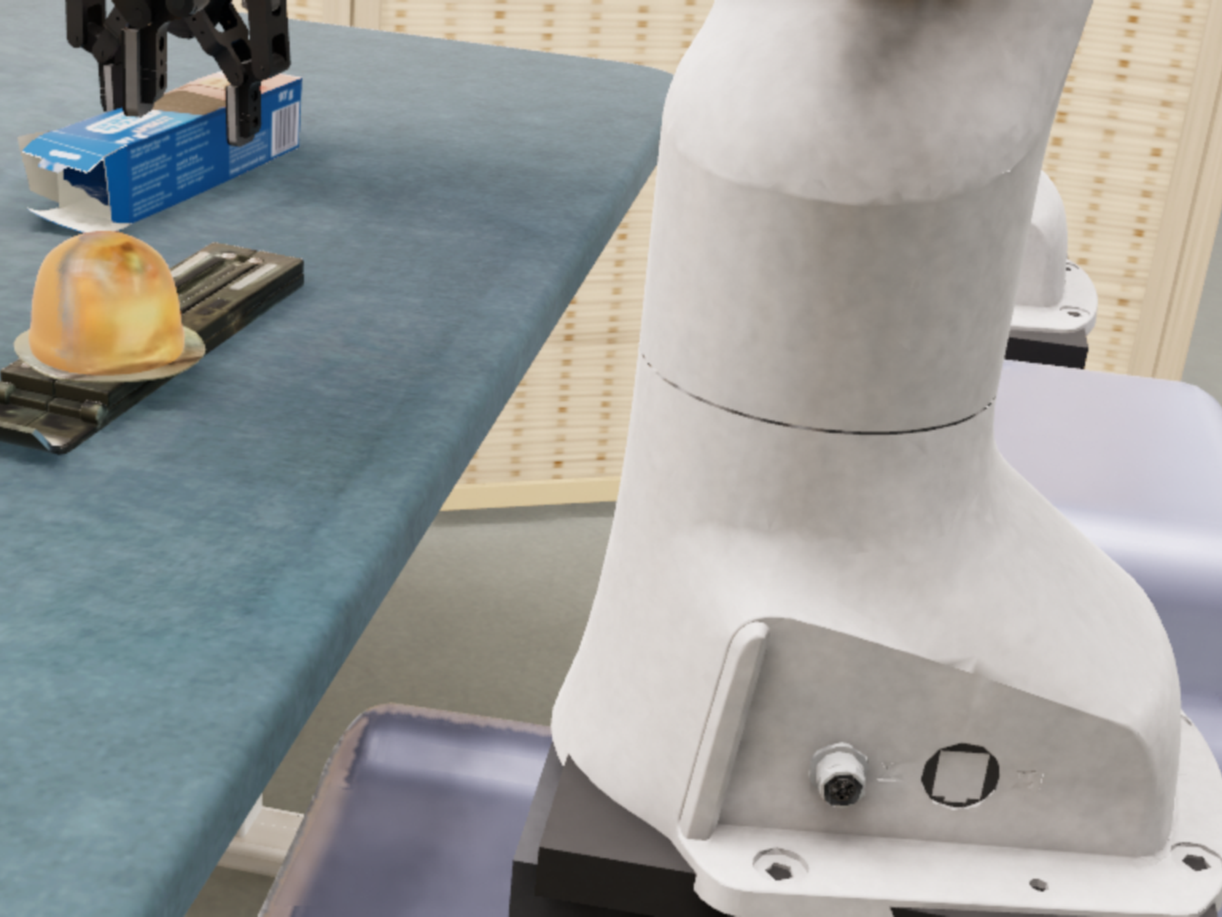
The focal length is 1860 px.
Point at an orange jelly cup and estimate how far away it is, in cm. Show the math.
Position in the image: (123, 322)
Endpoints: (109, 231), (109, 381)
Size in the image = 381 - 231 = 150 px
Physical size ≈ 7.1 cm
Distance from the camera = focal length * physical size / size in the image = 1860 * 7.1 / 150 = 88.0 cm
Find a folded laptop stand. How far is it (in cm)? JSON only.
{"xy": [46, 421], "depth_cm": 82.8}
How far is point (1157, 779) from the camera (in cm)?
55.7
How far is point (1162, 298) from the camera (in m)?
2.203
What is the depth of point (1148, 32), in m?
2.095
